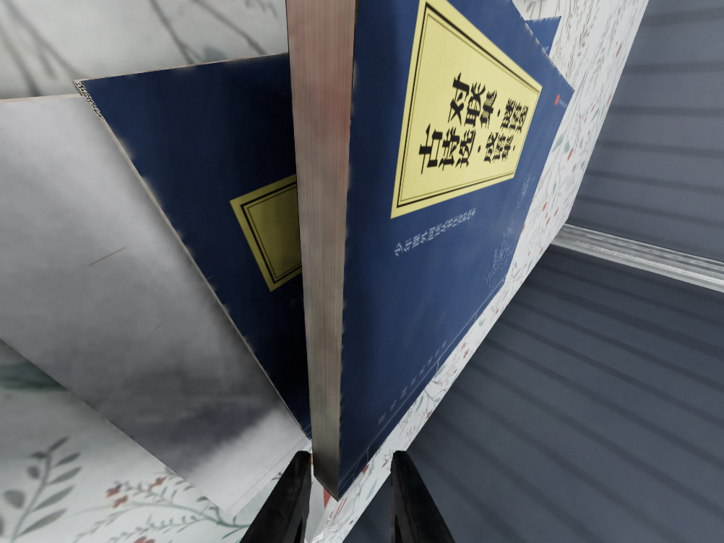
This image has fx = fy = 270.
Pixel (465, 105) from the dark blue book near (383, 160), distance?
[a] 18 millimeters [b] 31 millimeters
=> b
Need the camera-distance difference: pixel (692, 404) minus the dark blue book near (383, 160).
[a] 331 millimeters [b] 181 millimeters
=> a
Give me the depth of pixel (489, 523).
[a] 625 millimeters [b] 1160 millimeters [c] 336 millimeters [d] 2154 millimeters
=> c
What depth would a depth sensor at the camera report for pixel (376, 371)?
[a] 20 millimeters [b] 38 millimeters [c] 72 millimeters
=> c
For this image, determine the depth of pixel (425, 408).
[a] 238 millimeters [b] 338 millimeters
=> b
